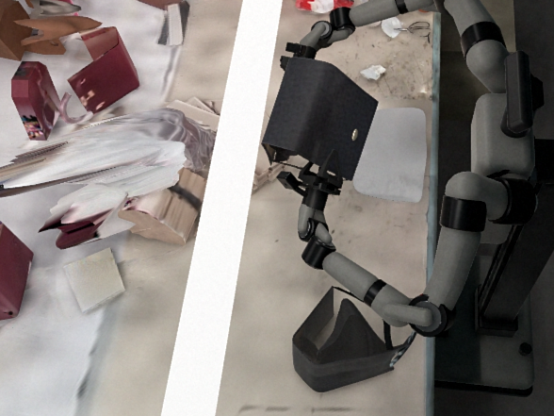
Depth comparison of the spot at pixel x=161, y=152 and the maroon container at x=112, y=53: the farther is the maroon container at x=112, y=53.
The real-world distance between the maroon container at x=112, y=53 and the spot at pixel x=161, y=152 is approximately 0.51 meters.
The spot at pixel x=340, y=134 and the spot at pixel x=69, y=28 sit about 1.17 meters from each other.
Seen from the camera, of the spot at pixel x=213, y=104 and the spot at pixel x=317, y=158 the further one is the spot at pixel x=213, y=104.
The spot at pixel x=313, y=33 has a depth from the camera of 1.75 meters.
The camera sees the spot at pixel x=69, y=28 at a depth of 2.30 meters.
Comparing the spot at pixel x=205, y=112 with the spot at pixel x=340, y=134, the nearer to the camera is the spot at pixel x=340, y=134.
